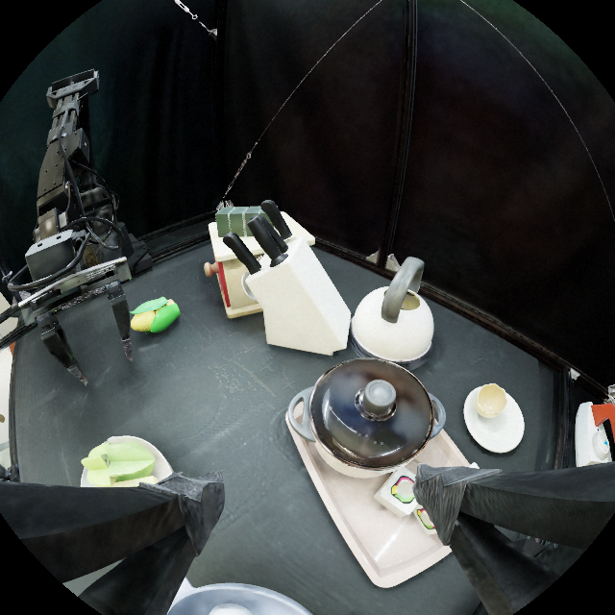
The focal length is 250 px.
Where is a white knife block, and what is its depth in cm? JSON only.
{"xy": [313, 312], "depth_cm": 29.3}
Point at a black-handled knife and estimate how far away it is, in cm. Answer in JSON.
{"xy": [252, 262], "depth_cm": 27.6}
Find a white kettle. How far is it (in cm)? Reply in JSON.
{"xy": [406, 332], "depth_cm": 29.9}
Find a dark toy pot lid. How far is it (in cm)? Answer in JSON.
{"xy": [394, 416], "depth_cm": 19.1}
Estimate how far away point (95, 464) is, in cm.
14.5
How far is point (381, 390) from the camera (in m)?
0.192
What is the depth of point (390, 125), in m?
0.356
